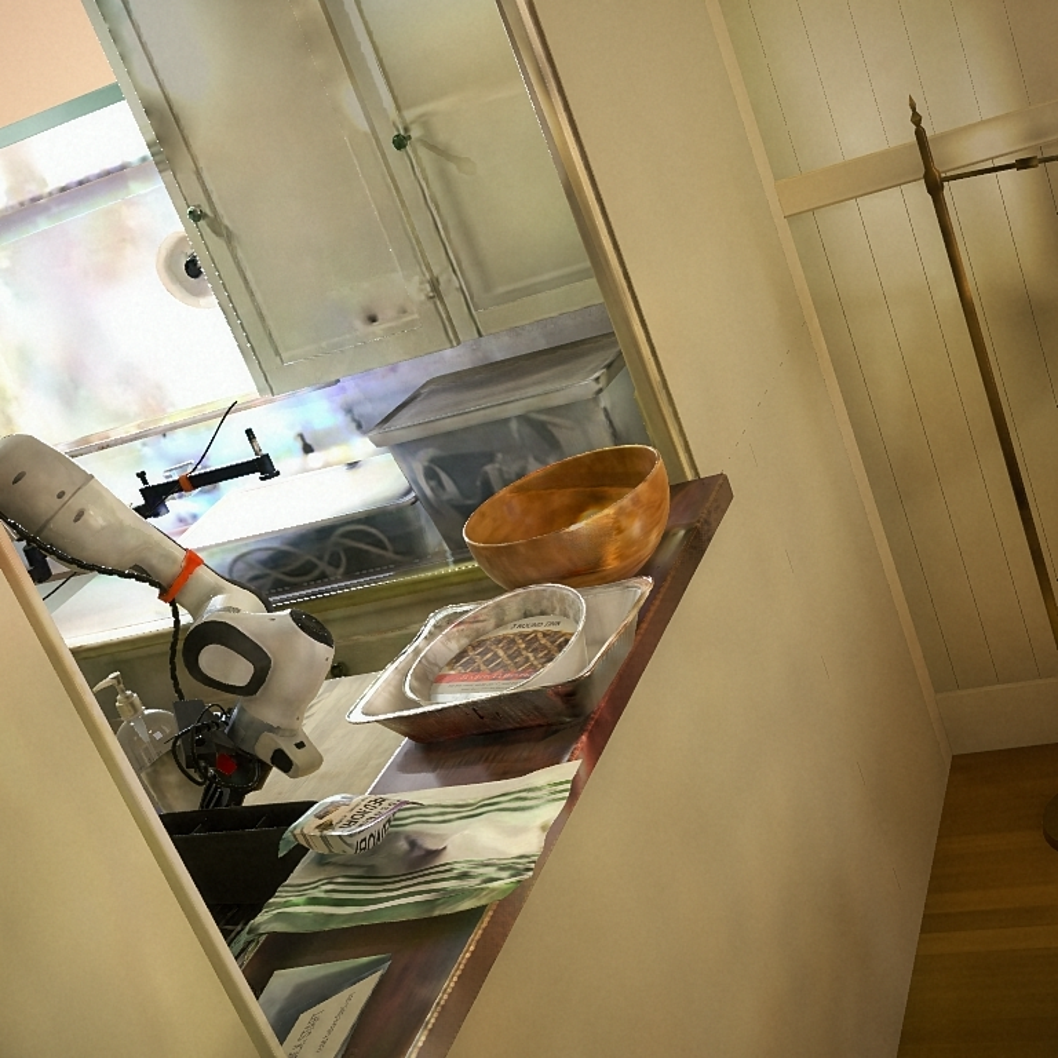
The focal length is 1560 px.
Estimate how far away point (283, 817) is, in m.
1.787
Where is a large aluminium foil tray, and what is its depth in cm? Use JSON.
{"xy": [440, 722], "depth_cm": 173.8}
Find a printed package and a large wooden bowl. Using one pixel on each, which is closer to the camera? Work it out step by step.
Printed package: pixel (325, 828), depth ~ 154.4 cm
Large wooden bowl: pixel (590, 513), depth ~ 211.6 cm
Comparison: 154.4 < 211.6
Closer to the camera: printed package
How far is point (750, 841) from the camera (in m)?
2.174
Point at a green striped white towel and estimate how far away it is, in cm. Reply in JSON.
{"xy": [509, 823], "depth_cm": 152.8}
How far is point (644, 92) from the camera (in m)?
2.358
